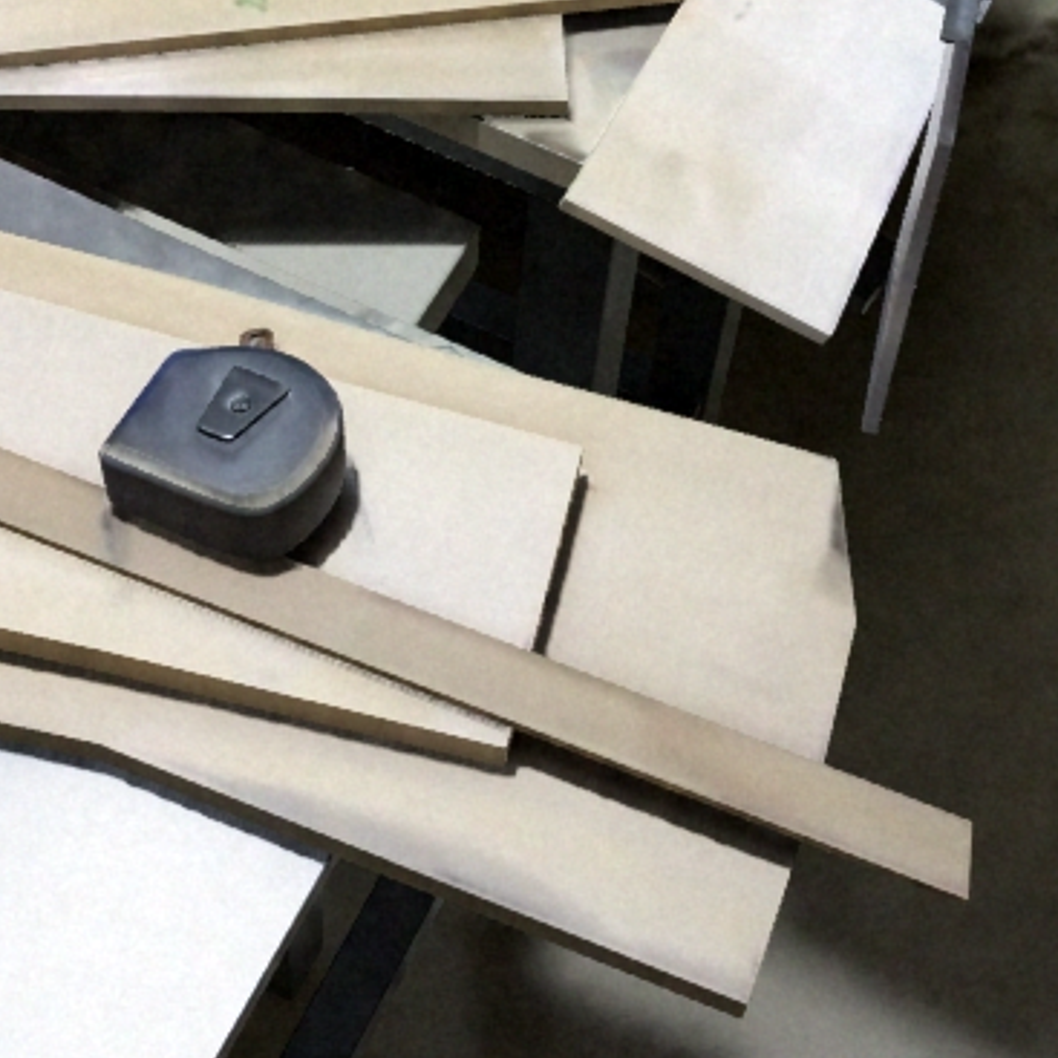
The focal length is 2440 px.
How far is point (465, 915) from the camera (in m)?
1.843
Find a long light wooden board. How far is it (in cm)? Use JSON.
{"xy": [667, 926], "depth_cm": 93.6}
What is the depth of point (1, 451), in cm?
99.5
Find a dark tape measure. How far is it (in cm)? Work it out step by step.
Position in the image: (211, 448)
Edges: (147, 384), (325, 518)
Size in pixels = sqrt((325 - 147)**2 + (518 - 384)**2) = 223 px
Actual size ~ 8.9 cm
Distance from the camera = focal length * actual size / size in pixels = 2440 * 8.9 / 223 = 97.4 cm
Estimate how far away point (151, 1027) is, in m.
0.910
